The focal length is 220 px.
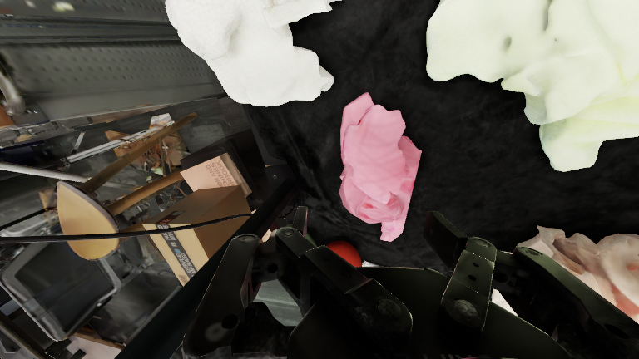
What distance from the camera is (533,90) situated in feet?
0.657

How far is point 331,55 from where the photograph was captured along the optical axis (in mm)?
288

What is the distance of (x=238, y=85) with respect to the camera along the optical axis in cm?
32.0

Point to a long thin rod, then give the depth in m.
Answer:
[82,179], 1.261 m

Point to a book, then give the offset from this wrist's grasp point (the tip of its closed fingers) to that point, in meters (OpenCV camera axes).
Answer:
(212, 170), offset (-0.470, -0.061, 0.717)

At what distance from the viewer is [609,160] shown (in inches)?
10.02

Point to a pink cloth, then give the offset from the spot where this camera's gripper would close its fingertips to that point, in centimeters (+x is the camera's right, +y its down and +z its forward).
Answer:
(394, 156), offset (7.3, -5.8, 14.0)

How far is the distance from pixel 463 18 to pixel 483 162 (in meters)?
0.176

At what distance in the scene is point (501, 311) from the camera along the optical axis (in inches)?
2.95

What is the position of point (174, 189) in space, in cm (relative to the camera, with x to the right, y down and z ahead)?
(-106.9, 7.7, 160.2)

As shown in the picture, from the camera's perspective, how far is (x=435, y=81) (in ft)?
0.883

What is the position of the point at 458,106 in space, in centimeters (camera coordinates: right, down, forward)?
(17.5, -9.1, 27.3)

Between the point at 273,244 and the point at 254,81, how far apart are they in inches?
9.82

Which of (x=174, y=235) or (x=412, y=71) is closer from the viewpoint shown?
(x=412, y=71)

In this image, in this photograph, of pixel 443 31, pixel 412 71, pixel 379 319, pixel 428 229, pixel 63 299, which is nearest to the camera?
pixel 379 319

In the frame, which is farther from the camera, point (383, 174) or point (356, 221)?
point (356, 221)

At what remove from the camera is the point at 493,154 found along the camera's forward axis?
0.286 m

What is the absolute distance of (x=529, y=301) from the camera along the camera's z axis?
3.80 inches

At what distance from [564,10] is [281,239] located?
0.914 feet

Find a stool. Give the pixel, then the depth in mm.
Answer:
[79, 211], 872 mm

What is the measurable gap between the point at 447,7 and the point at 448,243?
0.238m
